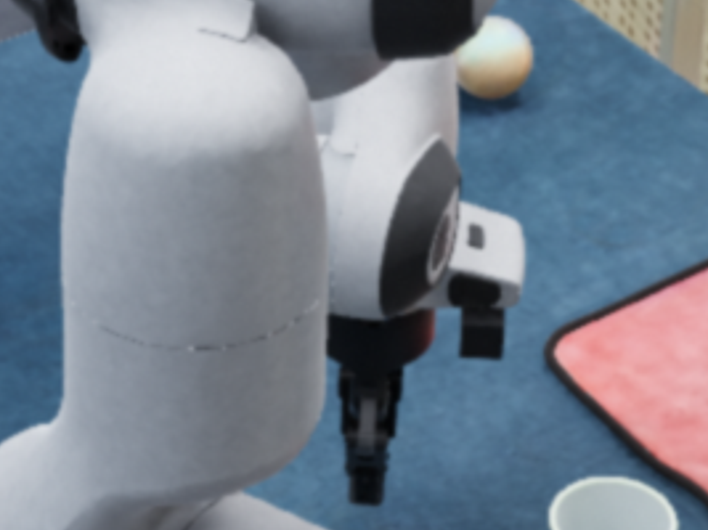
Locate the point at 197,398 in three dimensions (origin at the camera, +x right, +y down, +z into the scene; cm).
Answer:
(-6.3, 5.4, 106.5)

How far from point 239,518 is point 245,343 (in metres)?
0.149

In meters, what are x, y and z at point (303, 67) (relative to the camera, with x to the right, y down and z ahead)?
(-0.023, -0.091, 1.228)

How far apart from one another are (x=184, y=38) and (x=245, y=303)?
10.7 cm

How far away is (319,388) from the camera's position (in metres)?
1.111

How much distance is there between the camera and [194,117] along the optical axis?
3.303ft

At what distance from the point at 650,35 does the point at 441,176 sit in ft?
4.675

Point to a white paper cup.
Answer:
(635, 523)

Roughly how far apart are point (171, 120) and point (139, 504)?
190mm

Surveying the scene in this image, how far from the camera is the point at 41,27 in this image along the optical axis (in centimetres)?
106.1

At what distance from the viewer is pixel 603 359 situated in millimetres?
1874

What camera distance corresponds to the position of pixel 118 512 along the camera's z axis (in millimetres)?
1124

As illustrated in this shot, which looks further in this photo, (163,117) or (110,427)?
(110,427)

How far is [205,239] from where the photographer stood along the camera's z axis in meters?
1.022

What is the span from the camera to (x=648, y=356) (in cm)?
187.7

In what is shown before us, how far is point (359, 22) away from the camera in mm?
1047
